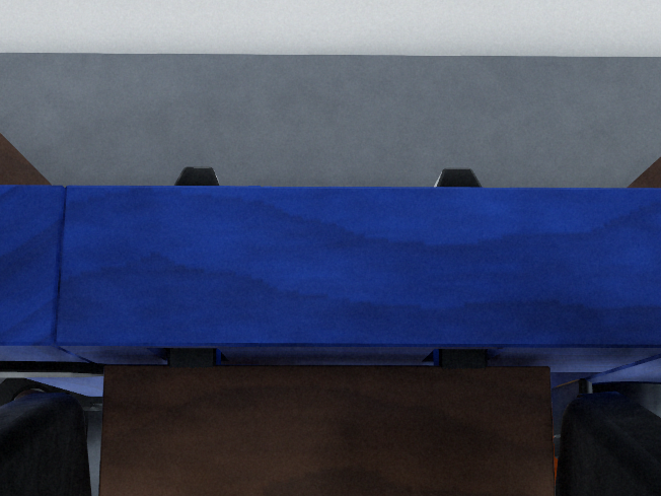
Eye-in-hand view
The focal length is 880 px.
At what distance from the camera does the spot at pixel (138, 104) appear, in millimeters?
180 millimeters
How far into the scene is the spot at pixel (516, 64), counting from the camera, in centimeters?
18.2 centimeters
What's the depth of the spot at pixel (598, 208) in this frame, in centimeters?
8.7 centimeters
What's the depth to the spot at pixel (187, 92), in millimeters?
180 millimeters
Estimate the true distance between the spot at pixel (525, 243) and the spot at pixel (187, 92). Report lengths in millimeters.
111 millimeters
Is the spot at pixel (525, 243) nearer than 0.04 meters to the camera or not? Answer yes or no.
no
